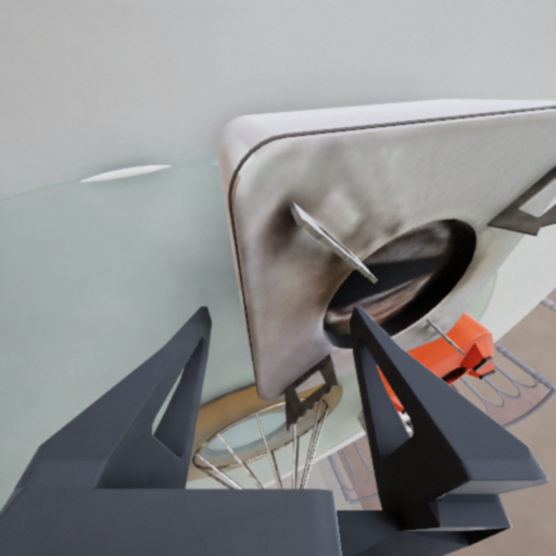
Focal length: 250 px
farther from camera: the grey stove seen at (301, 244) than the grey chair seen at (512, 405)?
Nope
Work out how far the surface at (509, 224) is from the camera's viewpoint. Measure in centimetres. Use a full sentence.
In camera coordinates, the surface at (509, 224) has a depth of 11.6 centimeters.
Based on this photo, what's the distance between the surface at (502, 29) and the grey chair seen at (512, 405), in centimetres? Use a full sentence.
As the crow flies, the surface at (502, 29) to the grey chair seen at (512, 405) is 125.3 centimeters.
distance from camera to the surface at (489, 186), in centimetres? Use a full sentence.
Looking through the camera, the surface at (489, 186) is about 10.4 centimeters away.
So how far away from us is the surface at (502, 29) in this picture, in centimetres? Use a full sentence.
The image puts the surface at (502, 29) at a depth of 15.8 centimeters.
